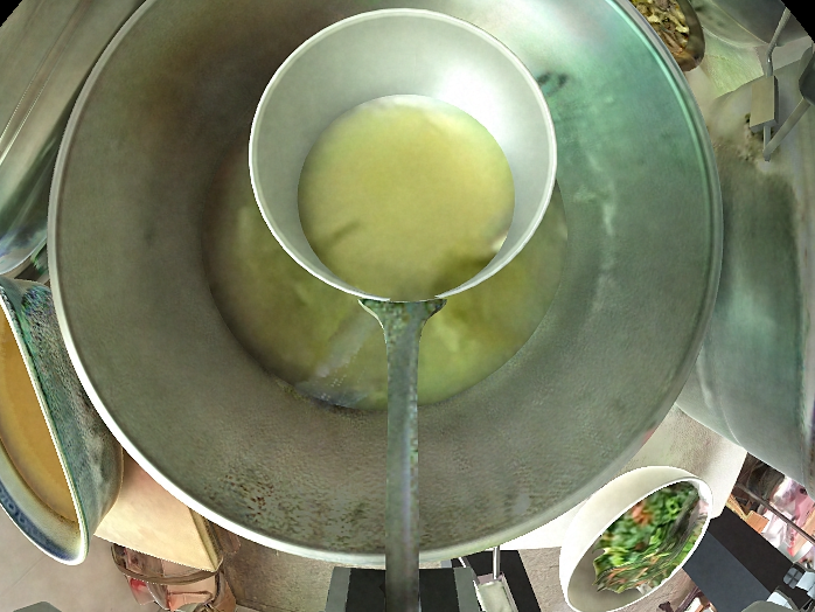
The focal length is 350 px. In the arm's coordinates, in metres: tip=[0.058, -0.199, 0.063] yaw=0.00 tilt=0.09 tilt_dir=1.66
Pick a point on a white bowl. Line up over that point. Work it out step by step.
White bowl: pixel (603, 578)
Where the gripper would land: (403, 422)
Error right in the image ≈ 0.162 m
Error up in the image ≈ -0.143 m
Image right, in the arm's axes = (cos(yaw), sin(yaw)) = (cos(0.00), sin(0.00)) = (1.000, 0.000)
Image up, in the arm's axes = (-sin(yaw), cos(yaw)) = (0.000, 1.000)
Move = error right * image right + error up * image up = 0.162 * (1.000, 0.000) + (-0.143) * (0.000, 1.000) = (0.162, -0.143) m
Goal = tip + move = (0.058, -0.199) + (0.162, -0.143) = (0.220, -0.342) m
Length of the move = sqrt(0.162^2 + (-0.143)^2) = 0.216 m
Lined up to begin with (within 0.02 m)? 0.216 >= 0.02, so no
